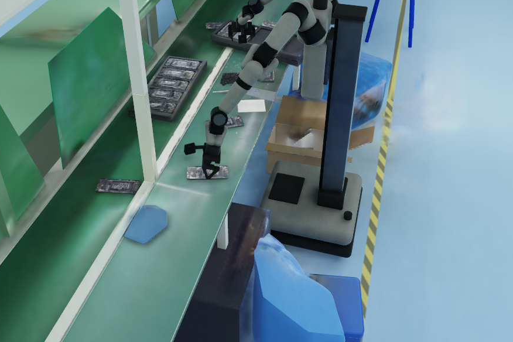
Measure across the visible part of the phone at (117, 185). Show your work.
True size ≈ 16.5 cm
Endpoints: (97, 185), (138, 187)
Apparent size = √((138 − 97)² + (187 − 185)²) = 41 px
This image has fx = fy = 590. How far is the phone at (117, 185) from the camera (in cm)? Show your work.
Distance from the camera = focal length × true size ÷ apparent size = 590 × 16.5 ÷ 41 = 237.4 cm
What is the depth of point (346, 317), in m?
2.22
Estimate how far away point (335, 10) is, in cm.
237.4
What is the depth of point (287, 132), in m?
3.44
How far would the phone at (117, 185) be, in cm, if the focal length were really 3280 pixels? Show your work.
Distance from the camera = focal length × true size ÷ apparent size = 3280 × 16.5 ÷ 41 = 1320.0 cm
